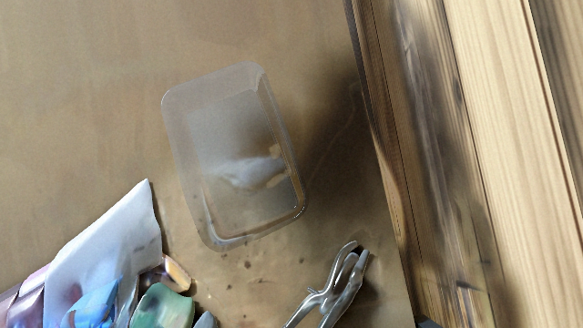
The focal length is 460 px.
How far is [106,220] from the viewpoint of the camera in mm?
519

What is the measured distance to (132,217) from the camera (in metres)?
0.520

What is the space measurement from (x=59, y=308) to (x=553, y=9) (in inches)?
20.60

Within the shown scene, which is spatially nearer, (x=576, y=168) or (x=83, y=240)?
(x=576, y=168)

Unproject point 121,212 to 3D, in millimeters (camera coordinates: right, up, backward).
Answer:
(-192, -55, -521)

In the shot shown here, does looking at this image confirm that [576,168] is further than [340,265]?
No

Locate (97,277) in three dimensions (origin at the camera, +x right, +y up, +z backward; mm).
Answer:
(-210, -123, -500)

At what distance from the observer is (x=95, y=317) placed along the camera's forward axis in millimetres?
478

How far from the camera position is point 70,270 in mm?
500

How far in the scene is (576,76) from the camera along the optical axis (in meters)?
0.296

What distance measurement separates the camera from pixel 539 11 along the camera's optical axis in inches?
12.73

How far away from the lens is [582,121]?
0.975 feet

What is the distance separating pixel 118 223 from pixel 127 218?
0.010m

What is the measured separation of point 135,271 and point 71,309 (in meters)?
0.073

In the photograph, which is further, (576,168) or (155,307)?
(155,307)

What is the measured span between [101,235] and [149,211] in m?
0.057

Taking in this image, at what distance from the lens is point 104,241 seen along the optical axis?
51.1 centimetres
